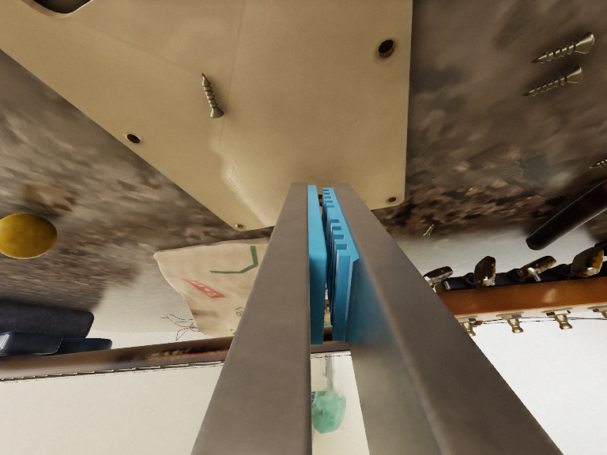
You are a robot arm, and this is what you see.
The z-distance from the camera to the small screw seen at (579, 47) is 53 mm.
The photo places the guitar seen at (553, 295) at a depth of 132 mm.
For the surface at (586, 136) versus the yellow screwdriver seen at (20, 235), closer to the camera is the surface at (586, 136).
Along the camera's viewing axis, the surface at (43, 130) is 79 mm out.
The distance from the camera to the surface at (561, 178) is 97 mm.
